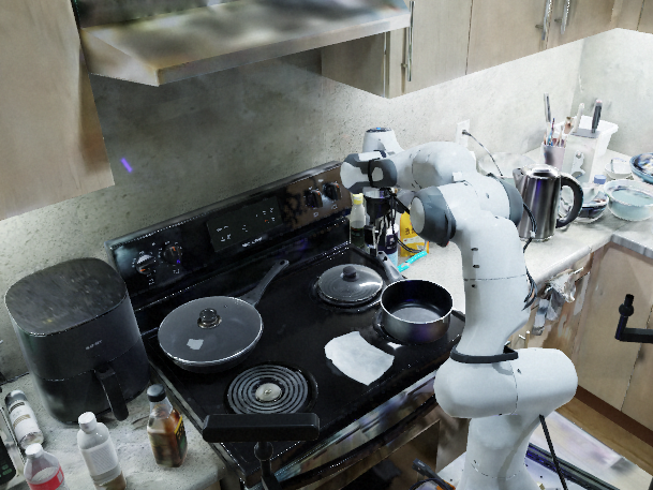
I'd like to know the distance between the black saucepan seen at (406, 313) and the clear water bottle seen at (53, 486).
About 0.96m.
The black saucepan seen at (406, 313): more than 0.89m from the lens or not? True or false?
True.
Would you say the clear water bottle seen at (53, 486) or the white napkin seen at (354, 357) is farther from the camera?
The white napkin.
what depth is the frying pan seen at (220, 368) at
About 1.53m.
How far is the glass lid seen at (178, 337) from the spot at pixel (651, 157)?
About 1.93m.
